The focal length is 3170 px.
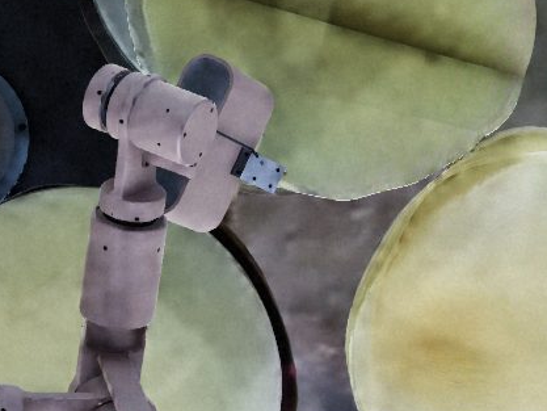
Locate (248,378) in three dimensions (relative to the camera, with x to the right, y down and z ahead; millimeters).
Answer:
(-25, 174, 3187)

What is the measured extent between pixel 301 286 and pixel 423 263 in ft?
2.80

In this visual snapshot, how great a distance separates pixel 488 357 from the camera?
314.9 centimetres

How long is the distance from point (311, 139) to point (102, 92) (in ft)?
1.34

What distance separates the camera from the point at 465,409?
3.14 m

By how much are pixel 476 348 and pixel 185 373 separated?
0.960 feet

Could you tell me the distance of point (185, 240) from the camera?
126.15 inches

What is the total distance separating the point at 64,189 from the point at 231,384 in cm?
26.0

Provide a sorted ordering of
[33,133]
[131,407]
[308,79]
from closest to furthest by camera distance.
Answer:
[131,407] → [308,79] → [33,133]

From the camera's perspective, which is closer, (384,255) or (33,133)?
(384,255)

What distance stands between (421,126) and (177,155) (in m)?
0.47

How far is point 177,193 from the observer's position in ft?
9.28

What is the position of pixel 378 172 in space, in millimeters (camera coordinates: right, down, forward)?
(101, -31, 3044)

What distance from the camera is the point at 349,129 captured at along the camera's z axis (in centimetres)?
305.5

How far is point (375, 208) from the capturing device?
4011mm

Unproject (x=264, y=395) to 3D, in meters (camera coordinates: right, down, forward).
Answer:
(-0.009, 0.191, 3.188)

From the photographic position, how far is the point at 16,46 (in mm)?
3992

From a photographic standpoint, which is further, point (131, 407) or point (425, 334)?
point (425, 334)

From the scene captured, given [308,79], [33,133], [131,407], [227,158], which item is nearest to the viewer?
[131,407]

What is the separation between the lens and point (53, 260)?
3194 mm

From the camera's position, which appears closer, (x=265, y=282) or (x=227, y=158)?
(x=227, y=158)

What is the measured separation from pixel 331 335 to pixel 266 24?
95.5 cm

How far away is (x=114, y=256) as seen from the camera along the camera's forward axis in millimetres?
2715
